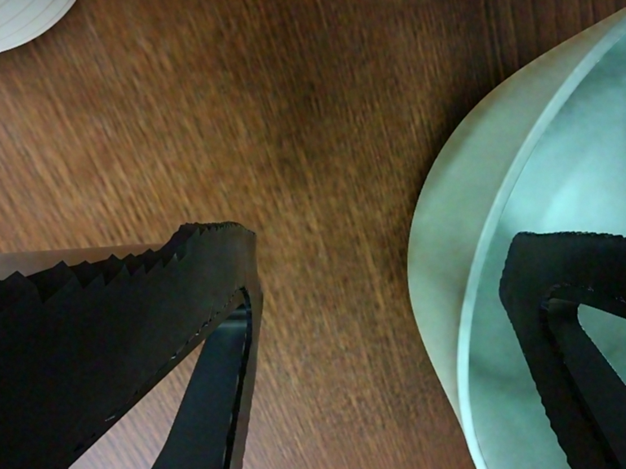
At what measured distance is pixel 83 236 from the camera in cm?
9.1

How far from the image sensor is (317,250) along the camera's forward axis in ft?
0.342

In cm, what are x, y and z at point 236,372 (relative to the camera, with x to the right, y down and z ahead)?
(-1.1, 2.1, 6.1)

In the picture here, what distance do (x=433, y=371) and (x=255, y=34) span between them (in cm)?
10.3

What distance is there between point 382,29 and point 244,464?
120mm

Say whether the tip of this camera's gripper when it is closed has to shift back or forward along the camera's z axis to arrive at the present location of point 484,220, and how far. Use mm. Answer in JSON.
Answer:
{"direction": "back", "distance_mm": 21}

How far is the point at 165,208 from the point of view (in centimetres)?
9.4

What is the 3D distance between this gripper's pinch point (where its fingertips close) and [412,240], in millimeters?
19

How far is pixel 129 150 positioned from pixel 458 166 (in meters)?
0.069

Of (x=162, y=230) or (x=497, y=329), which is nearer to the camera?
(x=162, y=230)

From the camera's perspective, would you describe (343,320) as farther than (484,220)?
Yes

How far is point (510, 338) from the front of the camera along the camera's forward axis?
120mm

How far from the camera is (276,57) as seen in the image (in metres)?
0.091

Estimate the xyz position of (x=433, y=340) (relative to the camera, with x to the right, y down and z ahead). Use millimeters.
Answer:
(24, 21, 80)

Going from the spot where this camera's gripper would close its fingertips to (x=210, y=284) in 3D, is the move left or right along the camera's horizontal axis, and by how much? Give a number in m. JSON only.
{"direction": "left", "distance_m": 0.024}

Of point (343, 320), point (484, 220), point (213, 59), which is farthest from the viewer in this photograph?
point (343, 320)

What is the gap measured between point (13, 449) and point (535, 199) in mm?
120

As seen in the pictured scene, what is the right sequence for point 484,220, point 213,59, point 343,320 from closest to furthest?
point 484,220
point 213,59
point 343,320

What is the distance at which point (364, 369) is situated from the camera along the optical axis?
4.57 inches

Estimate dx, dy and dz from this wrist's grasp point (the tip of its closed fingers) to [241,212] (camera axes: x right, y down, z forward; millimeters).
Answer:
(-31, -12, 18)

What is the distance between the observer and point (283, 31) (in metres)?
0.090

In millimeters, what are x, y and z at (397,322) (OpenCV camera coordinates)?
(24, 25, 115)

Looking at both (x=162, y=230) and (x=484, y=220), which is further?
(x=162, y=230)

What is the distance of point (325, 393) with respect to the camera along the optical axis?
4.54 inches

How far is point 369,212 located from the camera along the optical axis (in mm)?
105
